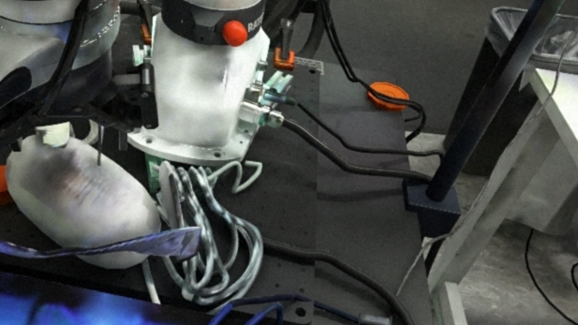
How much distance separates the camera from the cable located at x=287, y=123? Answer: 25in
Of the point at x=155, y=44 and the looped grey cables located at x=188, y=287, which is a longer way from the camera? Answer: the point at x=155, y=44
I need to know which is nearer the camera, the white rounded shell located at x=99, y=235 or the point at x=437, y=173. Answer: the white rounded shell located at x=99, y=235
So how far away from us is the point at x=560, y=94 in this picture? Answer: 39in
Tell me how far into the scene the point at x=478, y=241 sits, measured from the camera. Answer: 50in
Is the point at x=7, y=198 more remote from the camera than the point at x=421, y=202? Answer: no
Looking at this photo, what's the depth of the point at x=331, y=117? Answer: 32in
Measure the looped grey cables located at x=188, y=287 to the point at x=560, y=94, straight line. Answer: 30in
